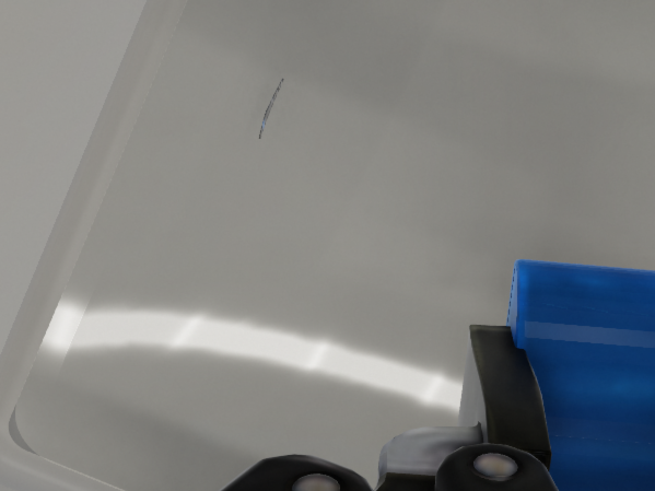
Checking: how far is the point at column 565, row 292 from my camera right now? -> about 15.8 centimetres
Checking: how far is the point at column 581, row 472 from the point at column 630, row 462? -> about 0.7 centimetres
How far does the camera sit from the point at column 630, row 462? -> about 15.9 centimetres
